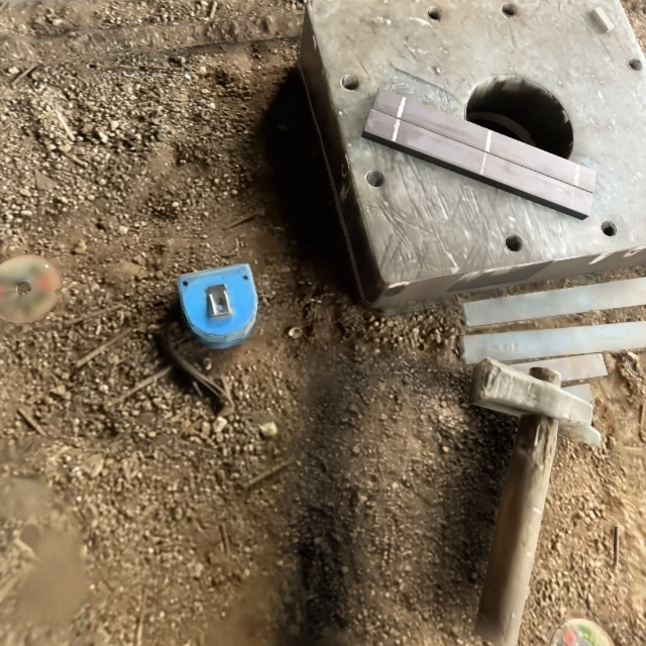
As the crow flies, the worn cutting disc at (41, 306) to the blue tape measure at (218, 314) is six inches.
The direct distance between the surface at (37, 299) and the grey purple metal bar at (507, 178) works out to sixteen inches.
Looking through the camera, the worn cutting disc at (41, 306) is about sixteen inches away.
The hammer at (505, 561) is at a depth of fifteen inches.
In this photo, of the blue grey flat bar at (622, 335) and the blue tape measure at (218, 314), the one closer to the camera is the blue tape measure.
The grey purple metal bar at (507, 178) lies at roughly seventeen inches from the camera.
